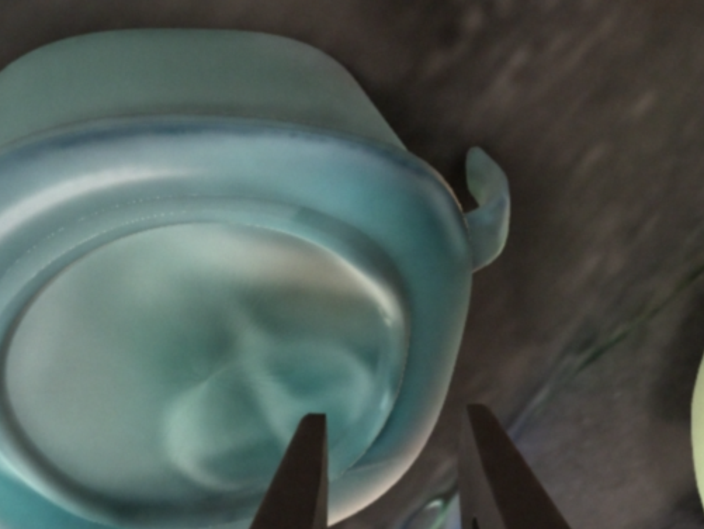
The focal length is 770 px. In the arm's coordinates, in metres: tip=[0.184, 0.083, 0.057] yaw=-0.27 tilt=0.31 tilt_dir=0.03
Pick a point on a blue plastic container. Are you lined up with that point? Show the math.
Blue plastic container: pixel (146, 301)
Where the gripper would land: (296, 223)
Gap right in the image ≈ -0.033 m
Gap up in the image ≈ -0.019 m
Image right, in the arm's axes = (cos(yaw), sin(yaw)) = (cos(-0.27), sin(-0.27)) = (0.964, -0.267)
Image up, in the arm's axes = (-sin(yaw), cos(yaw)) = (0.267, 0.964)
Move = gap right × image right + gap up × image up = -0.033 × (0.964, -0.267) + (-0.019) × (0.267, 0.964) = (-0.037, -0.010) m
Target = tip + move = (0.184, 0.083) + (-0.037, -0.010) = (0.147, 0.073) m
Length of the move = √((-0.037)² + (-0.010)²) = 0.038 m
Lined up (within 0.02 m)? 0.038 ≥ 0.02, so no
